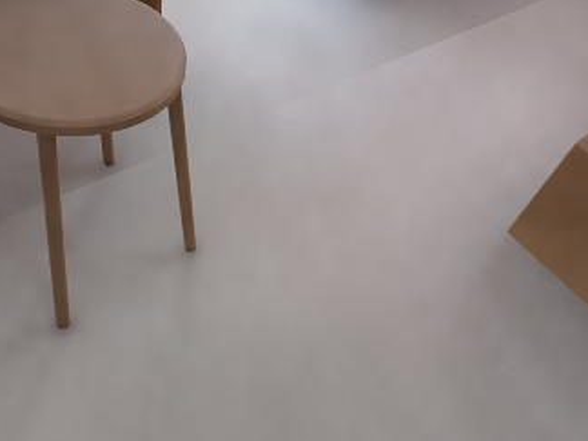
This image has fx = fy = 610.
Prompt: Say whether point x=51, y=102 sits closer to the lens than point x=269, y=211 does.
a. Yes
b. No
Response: a

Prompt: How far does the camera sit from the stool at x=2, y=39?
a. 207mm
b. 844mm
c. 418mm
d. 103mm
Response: b

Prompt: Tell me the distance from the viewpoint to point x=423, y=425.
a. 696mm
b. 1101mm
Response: b

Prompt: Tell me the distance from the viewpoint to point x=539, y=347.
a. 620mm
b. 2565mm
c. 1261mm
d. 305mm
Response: c

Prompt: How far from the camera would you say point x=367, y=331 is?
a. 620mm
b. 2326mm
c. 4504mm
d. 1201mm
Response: d

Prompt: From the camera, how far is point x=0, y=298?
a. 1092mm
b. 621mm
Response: a

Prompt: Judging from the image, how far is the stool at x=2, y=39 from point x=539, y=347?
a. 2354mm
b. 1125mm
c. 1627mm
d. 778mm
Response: b

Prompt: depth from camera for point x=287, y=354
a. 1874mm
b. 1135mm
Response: b

